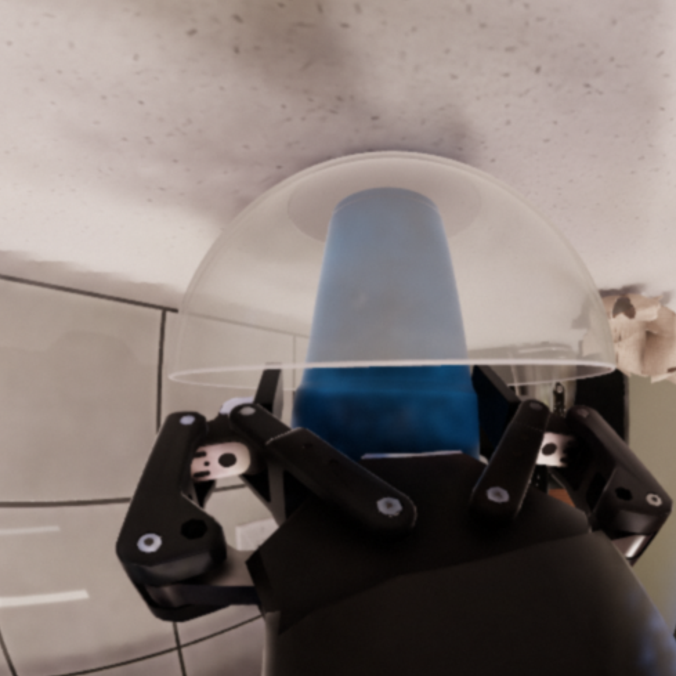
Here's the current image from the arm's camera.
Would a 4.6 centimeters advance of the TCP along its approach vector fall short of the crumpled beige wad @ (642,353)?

Yes

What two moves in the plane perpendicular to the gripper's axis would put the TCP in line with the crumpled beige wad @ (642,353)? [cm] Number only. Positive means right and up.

(31.6, -4.2)

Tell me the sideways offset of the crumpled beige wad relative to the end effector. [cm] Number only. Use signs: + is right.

31.6

